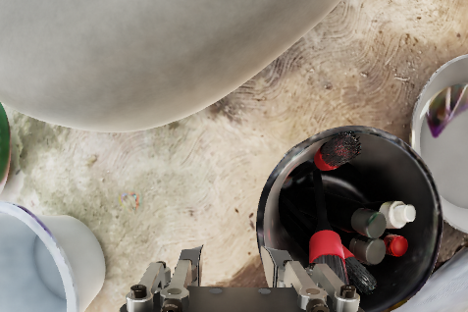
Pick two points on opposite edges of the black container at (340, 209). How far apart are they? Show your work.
Physical span ≈ 3.2 cm
Endpoints: (335, 226), (345, 197)
Span in the image = √((345 - 335)² + (226 - 197)²) = 31 px
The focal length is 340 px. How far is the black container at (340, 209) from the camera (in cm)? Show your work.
Depth = focal length · physical span / span in the image = 340 · 3.2 / 31 = 35.1 cm
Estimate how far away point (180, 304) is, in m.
0.115
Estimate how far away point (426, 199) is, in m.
0.271
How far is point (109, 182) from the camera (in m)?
0.495
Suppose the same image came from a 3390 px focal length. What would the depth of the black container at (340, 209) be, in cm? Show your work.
Depth = focal length · physical span / span in the image = 3390 · 3.2 / 31 = 349.9 cm
